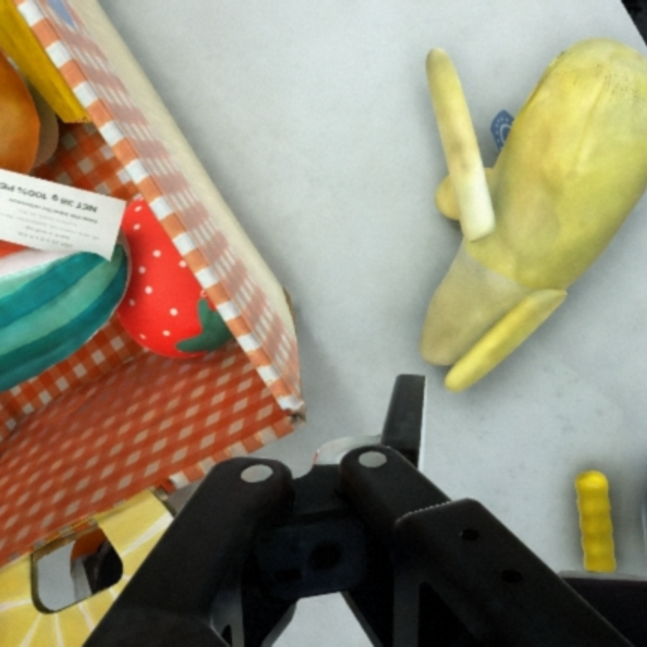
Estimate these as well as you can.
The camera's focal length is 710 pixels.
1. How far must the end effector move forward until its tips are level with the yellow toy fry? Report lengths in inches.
Roughly 4.7 inches.
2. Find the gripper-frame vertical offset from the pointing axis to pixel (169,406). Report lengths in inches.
Down 1.4 inches.
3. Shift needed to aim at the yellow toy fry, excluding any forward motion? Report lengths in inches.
Right 1.6 inches, down 5.1 inches.
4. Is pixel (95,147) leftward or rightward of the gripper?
Left.
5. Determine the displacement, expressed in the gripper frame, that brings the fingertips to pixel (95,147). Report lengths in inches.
Left 6.7 inches, up 1.9 inches, forward 4.8 inches.
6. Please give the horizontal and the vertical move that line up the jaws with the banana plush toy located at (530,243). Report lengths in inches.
Left 0.2 inches, up 0.9 inches.
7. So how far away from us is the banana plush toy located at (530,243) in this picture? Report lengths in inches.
Roughly 9.2 inches.
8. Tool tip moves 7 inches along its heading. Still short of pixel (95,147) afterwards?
No.
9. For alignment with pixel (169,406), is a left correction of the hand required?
Yes.
